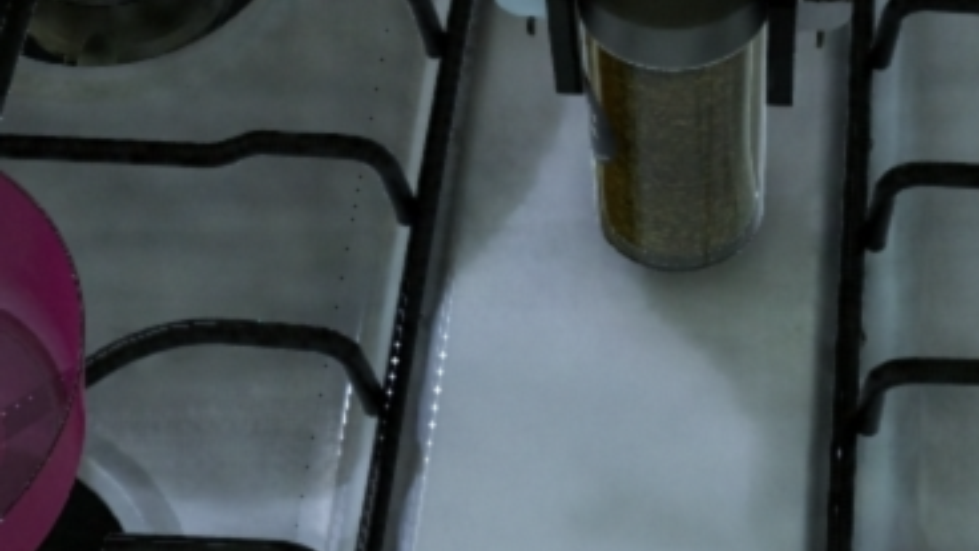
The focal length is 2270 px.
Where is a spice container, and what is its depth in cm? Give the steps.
Location: (703, 192)
Edge pixels: (590, 146), (765, 146)
Size in the image = 765 - 590 = 175 px
Real size ≈ 4.2 cm
Distance = focal length · real size / size in the image = 2270 · 4.2 / 175 = 54.5 cm
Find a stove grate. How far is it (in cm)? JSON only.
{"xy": [411, 288], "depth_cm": 57.9}
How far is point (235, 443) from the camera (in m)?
0.588
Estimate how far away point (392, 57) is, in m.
0.656
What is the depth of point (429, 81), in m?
0.640
